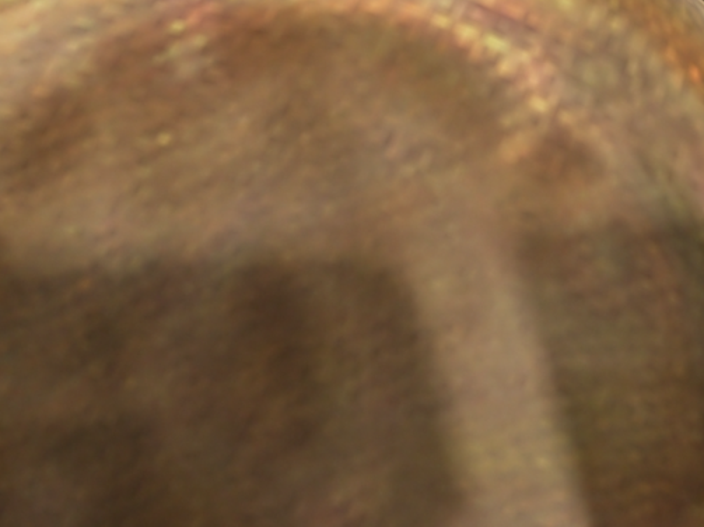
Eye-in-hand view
Camera distance of the spot at (x=620, y=248)?
About 4.3 in
How far off is the spot at (x=319, y=246) from whoever took this picture?
About 4.3 in
Camera distance of the spot at (x=319, y=378)?
About 4.2 in
What distance is the spot at (x=466, y=174) from the camera at?
About 4.3 in
